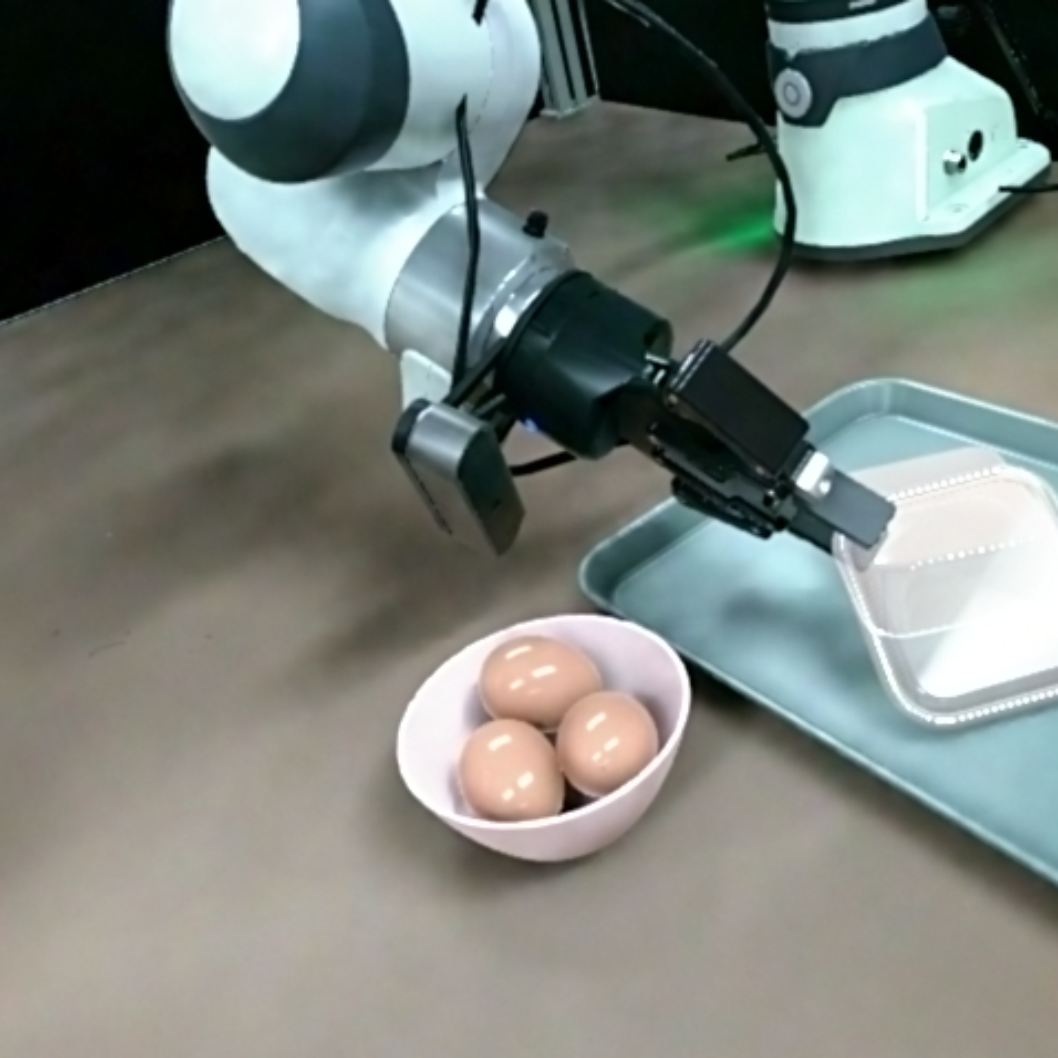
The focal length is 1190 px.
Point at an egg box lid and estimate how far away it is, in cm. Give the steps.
Pixel: (1008, 616)
Endpoints: (934, 480), (1022, 712)
Size in pixels = sqrt((1022 - 934)**2 + (712 - 480)**2) = 248 px
Real size ~ 10.4 cm
Distance from the camera = focal length * real size / size in pixels = 1190 * 10.4 / 248 = 49.9 cm
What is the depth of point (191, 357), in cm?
103.4
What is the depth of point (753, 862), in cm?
45.3
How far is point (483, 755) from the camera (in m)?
0.469
